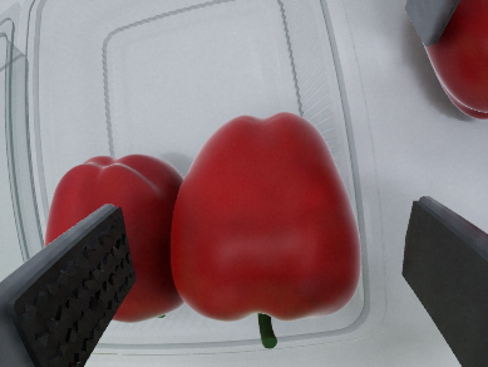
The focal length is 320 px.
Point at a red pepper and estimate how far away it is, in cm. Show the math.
Position in the image: (284, 196)
Edge pixels: (172, 266), (348, 193)
Span in the image = √((348 - 172)² + (266 - 193)²) = 191 px
Physical span ≈ 6.9 cm
Depth = focal length · physical span / span in the image = 320 · 6.9 / 191 = 11.6 cm
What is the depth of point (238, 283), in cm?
10.3
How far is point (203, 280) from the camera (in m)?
0.104
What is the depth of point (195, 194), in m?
0.113
